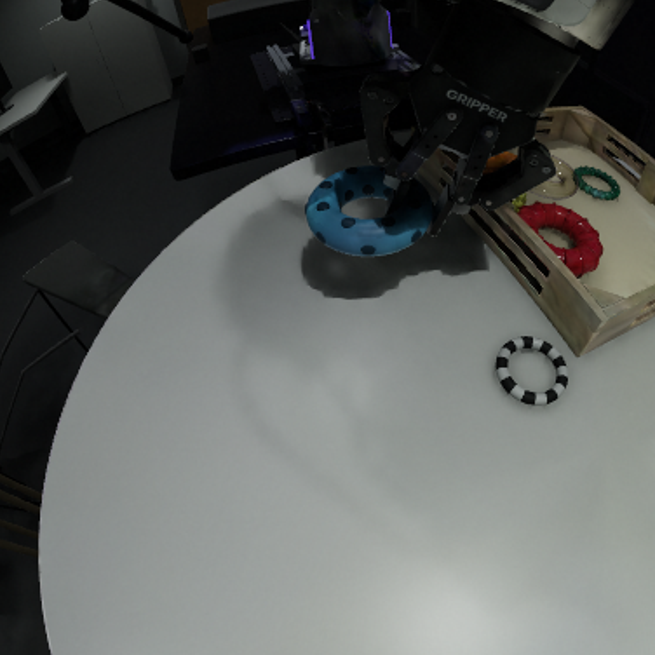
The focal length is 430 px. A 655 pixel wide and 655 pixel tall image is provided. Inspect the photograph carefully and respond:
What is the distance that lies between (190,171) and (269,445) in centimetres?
47.5

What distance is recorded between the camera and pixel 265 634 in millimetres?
219

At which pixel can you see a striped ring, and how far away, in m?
(509, 345), 0.314 m

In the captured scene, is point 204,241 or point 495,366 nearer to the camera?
point 495,366

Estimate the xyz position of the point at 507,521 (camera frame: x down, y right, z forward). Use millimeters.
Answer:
(127, 120, 245)

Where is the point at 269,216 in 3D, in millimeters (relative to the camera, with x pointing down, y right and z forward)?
(-120, -63, 449)

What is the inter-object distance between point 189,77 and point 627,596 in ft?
3.89

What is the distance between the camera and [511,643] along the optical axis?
19.6 cm

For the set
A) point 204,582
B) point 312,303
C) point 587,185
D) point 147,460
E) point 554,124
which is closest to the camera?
point 204,582

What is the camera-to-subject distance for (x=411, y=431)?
0.29 metres

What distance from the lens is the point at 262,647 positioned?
0.21 metres

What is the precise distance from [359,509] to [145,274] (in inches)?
12.55

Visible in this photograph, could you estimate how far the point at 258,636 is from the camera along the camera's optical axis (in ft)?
0.71

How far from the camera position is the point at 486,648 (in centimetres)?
19.7

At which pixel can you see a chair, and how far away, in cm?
(74, 279), 105.5 cm

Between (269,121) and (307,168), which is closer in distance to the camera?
(307,168)

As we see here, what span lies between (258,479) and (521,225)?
29.3 cm

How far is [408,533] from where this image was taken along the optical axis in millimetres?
250

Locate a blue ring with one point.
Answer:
[418, 209]

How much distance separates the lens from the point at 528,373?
30.8 cm
